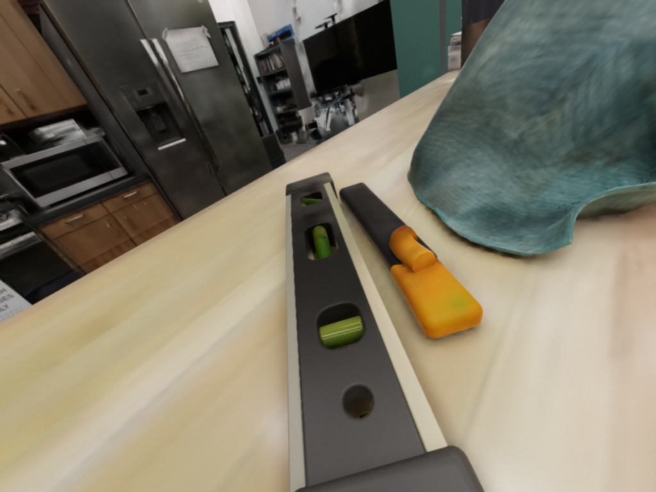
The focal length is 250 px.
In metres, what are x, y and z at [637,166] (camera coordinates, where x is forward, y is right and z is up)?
(0.130, 0.159, 0.041)

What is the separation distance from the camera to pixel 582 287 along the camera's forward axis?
0.315 feet

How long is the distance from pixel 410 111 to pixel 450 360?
0.43m

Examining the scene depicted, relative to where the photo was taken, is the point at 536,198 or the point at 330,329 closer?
the point at 330,329

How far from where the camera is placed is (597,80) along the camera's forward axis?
0.13 metres

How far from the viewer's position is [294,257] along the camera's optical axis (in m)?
0.13

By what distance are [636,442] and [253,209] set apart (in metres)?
0.25

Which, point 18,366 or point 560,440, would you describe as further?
point 18,366

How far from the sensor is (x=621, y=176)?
0.428ft

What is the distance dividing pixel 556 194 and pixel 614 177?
0.03 metres

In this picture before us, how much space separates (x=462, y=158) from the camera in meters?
0.16

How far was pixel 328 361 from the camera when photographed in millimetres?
79

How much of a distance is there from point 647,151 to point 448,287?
0.14 metres

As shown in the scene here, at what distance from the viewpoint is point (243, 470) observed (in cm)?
7.8

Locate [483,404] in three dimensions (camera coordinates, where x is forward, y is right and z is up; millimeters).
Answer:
(75, 46, -47)

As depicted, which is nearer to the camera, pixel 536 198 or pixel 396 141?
pixel 536 198

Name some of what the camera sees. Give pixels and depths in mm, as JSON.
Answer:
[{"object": "spirit level", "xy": [333, 300], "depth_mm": 98}]

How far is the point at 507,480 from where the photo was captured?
0.203 feet
